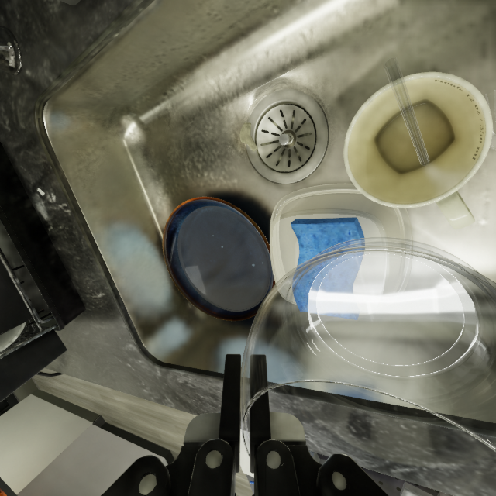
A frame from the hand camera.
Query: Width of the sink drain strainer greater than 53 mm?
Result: Yep.
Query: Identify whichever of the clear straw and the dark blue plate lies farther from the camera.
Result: The dark blue plate is further.
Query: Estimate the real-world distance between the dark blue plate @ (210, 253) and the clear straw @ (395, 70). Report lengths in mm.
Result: Close to 347 mm.
